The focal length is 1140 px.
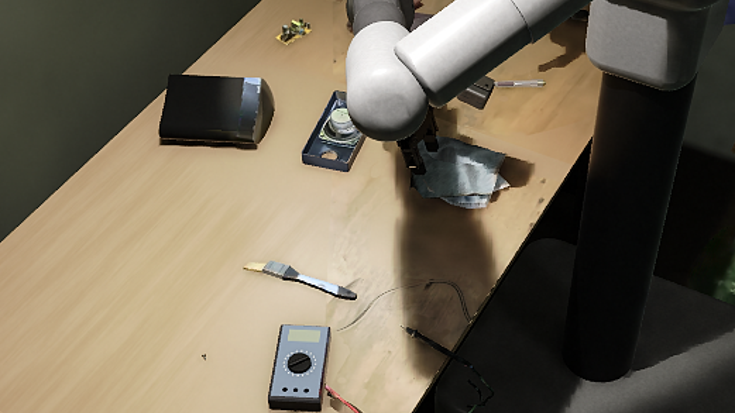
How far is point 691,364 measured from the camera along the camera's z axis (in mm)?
2036

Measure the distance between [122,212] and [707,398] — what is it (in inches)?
41.43

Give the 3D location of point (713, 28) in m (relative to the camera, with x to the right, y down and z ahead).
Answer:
(0.453, -0.233, 1.492)

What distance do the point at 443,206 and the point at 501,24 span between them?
55.7 cm

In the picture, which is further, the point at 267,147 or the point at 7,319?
the point at 267,147

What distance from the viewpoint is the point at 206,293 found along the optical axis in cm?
160.3

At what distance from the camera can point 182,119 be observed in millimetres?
1793

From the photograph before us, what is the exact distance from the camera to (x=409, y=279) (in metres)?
1.609

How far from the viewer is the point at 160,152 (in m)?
1.813

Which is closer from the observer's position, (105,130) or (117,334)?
(117,334)

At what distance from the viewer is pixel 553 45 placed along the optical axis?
6.486ft

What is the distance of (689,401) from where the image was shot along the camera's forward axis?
6.499 feet

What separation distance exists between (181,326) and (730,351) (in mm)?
1040

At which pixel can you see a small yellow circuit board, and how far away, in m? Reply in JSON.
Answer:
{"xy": [287, 33], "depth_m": 2.012}

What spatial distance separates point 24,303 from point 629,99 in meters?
0.888

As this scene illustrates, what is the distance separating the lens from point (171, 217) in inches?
67.35

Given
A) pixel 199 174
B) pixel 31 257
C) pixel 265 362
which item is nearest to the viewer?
pixel 265 362

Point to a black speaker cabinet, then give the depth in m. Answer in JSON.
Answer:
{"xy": [229, 117], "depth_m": 1.789}

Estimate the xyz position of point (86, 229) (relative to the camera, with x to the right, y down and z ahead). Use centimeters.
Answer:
(-41.7, 3.4, 170.0)

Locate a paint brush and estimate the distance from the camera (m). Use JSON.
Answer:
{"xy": [287, 275], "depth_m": 1.609}

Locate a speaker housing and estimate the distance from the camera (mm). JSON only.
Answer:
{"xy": [319, 150], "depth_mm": 1803}
